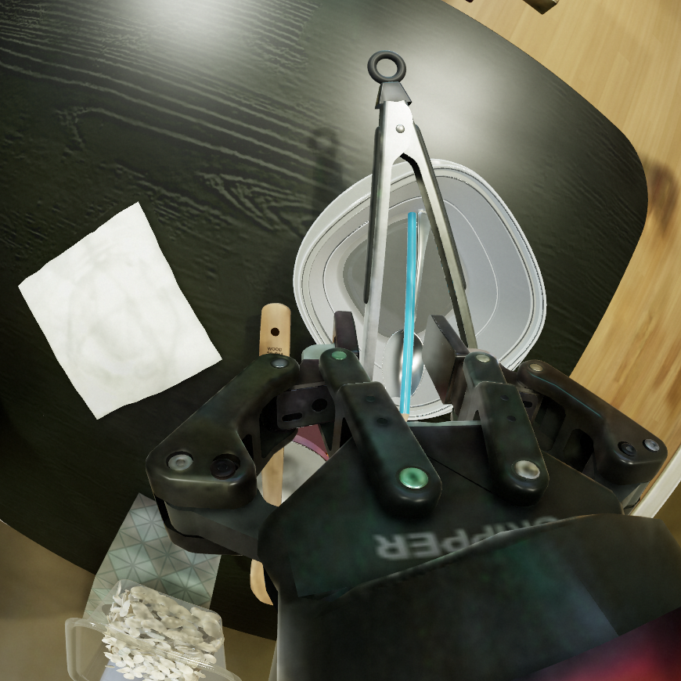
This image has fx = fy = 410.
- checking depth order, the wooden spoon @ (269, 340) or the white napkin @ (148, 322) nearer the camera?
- Closer: the wooden spoon
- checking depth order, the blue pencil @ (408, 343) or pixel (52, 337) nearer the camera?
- Closer: the blue pencil @ (408, 343)
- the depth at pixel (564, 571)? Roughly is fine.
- Pixel (564, 571) sits about 4 centimetres away.
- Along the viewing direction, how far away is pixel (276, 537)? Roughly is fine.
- Depth: 7 centimetres.
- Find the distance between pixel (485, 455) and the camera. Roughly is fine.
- Maybe 9 centimetres.
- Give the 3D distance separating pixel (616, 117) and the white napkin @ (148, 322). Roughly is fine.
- Just about 137 centimetres.
